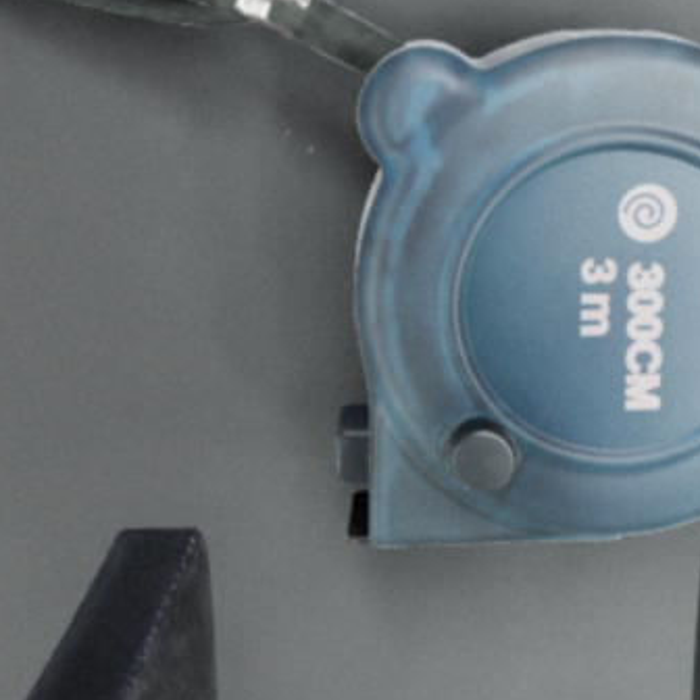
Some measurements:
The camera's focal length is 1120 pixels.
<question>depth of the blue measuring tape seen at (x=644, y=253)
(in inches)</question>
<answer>4.8 in</answer>
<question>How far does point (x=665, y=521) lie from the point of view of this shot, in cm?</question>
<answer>13.3 cm</answer>
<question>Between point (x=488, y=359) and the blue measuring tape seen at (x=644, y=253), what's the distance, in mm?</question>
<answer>21 mm</answer>
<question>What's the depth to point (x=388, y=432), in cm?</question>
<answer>13.4 cm</answer>
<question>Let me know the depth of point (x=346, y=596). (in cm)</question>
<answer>17.3 cm</answer>
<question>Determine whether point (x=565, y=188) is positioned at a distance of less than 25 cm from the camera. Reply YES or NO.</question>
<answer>YES</answer>
